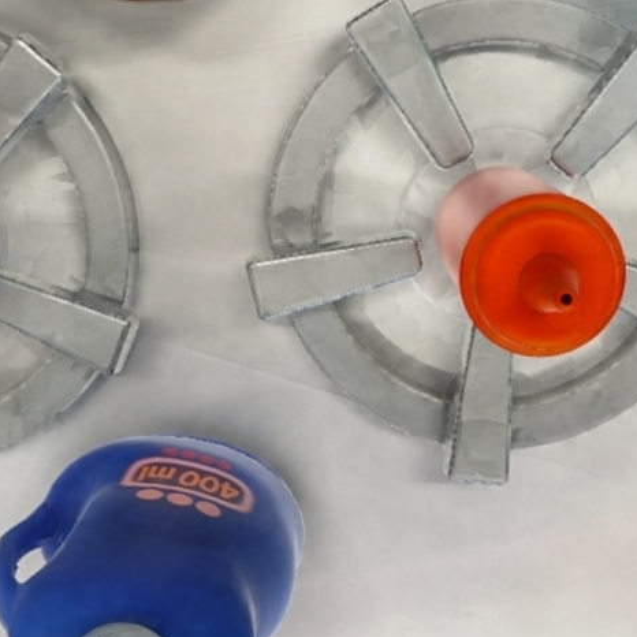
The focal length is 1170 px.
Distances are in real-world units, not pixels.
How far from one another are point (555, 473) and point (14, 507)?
0.543 feet

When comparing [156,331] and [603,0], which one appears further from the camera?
[156,331]

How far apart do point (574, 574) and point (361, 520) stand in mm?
68

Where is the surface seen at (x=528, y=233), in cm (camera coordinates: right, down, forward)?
(4.2, -1.7, 23.5)

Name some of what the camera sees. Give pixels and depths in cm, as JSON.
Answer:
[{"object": "blue bottle", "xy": [100, 537], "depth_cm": 27.8}, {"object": "orange bottle", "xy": [533, 257], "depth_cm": 23.5}]

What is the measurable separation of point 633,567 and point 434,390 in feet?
0.275

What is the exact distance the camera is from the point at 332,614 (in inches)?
14.45

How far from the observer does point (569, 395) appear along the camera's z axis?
1.110 feet

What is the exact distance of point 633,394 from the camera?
337mm

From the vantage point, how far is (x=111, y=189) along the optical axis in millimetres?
332

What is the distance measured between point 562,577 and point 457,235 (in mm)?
144

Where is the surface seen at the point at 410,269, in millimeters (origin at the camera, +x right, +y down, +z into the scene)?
(25, -13, 320)

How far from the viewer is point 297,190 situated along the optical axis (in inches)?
12.98

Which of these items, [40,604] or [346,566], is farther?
[346,566]

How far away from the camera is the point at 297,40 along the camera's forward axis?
1.092ft

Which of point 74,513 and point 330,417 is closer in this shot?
point 74,513

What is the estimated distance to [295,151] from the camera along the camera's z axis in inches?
12.89

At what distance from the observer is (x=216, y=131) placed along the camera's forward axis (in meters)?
0.339
